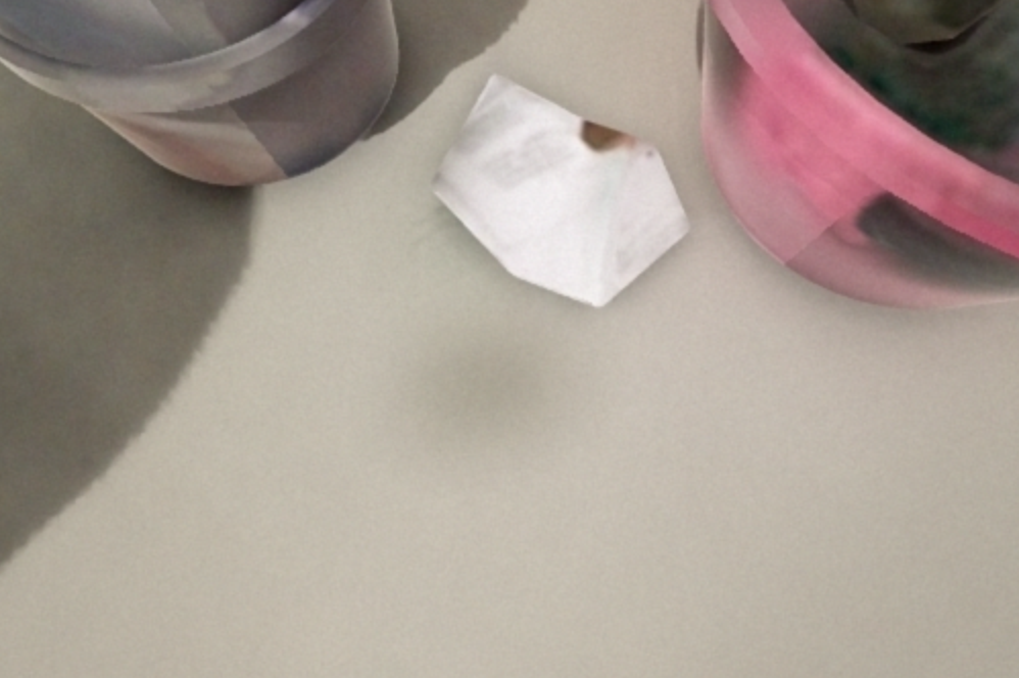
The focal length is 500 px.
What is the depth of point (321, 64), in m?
0.120
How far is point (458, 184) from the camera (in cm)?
13.0
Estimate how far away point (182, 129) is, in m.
0.120
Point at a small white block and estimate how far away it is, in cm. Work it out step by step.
Position in the image: (603, 207)
Edge pixels: (449, 150), (669, 246)
Size in the image = sqrt((669 - 449)^2 + (246 - 150)^2) = 240 px
Real size: about 6.4 cm
Distance = focal length * real size / size in the image = 500 * 6.4 / 240 = 13.3 cm
